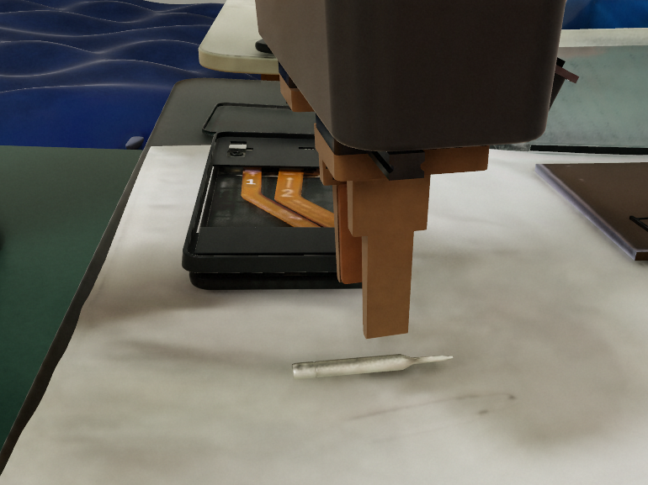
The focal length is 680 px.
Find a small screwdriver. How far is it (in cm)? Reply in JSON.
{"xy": [394, 365], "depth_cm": 23.9}
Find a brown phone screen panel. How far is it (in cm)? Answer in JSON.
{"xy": [597, 187], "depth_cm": 41.8}
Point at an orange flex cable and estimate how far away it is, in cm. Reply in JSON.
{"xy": [323, 218], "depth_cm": 33.2}
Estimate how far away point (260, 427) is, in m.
0.210
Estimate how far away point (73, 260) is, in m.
0.477
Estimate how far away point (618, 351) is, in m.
0.267
